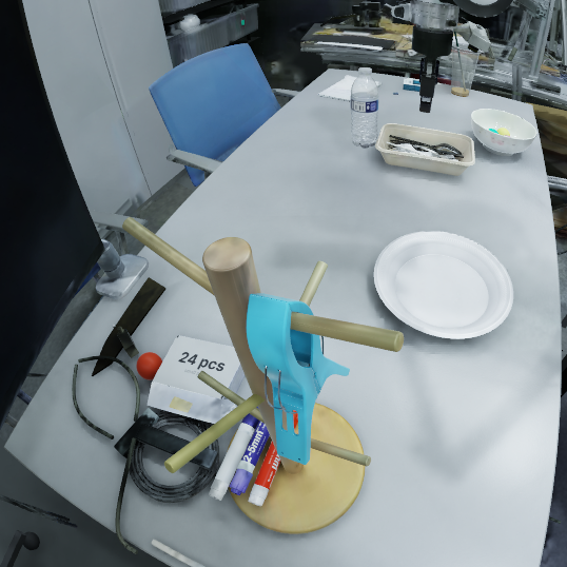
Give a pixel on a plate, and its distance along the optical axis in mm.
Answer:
(466, 297), 580 mm

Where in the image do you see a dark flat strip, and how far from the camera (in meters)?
[152, 290], 0.665 meters

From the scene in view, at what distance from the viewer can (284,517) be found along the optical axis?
1.268ft

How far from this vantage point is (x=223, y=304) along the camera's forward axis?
7.68 inches

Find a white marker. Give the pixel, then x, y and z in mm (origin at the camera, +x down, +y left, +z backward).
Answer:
(243, 440), at (182, 49, -440)

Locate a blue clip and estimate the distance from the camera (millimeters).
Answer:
[299,351], 237 millimeters

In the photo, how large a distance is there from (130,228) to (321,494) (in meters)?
0.348

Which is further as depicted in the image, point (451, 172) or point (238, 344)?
point (451, 172)

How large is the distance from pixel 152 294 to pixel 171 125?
2.351 ft

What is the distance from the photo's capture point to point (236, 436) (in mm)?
443

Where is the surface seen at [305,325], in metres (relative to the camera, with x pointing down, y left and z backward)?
(0.019, -0.010, -0.181)

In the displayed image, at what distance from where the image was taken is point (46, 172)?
1.225 feet

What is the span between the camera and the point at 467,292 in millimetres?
587

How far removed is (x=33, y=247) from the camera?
1.225 ft

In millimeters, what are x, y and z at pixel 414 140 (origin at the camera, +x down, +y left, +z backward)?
(-355, -311, -896)

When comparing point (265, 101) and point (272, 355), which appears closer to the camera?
point (272, 355)

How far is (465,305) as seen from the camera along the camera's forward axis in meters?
0.571

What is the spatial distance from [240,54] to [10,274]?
1.217m

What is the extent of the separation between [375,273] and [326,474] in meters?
0.313

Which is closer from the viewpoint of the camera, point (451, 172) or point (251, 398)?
point (251, 398)

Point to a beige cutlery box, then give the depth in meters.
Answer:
[390, 155], 0.821 meters

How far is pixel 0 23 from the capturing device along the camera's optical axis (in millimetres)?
251
